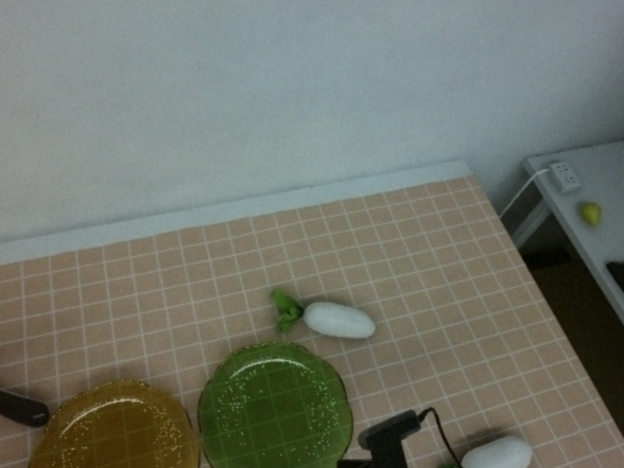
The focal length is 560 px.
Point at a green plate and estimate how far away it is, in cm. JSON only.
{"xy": [248, 434], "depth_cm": 91.0}
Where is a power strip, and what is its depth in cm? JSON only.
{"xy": [563, 183], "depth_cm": 127.2}
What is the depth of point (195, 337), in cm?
99.4
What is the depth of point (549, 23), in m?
0.976
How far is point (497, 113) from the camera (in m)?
1.164
